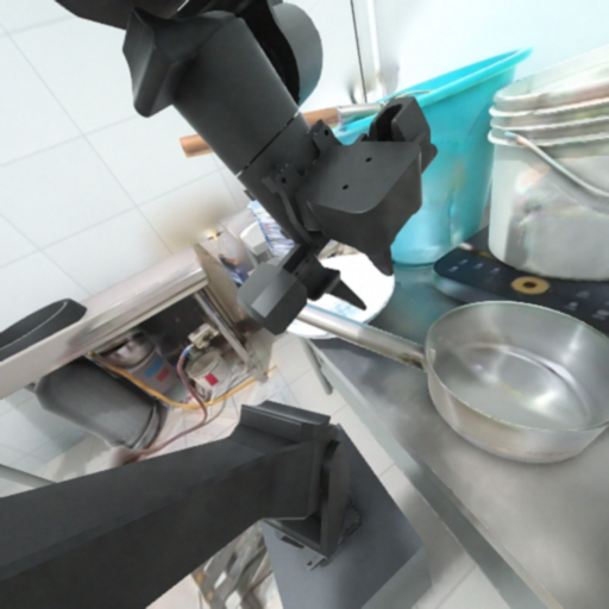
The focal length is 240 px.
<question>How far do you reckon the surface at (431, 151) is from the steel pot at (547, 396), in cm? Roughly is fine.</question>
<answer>32 centimeters</answer>
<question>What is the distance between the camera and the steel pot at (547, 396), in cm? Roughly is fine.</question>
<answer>27 centimeters</answer>
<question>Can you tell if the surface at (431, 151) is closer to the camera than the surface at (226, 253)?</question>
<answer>Yes</answer>
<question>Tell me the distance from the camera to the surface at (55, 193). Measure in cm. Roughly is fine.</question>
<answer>102 centimeters</answer>
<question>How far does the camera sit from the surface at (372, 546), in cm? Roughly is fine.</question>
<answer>23 centimeters</answer>
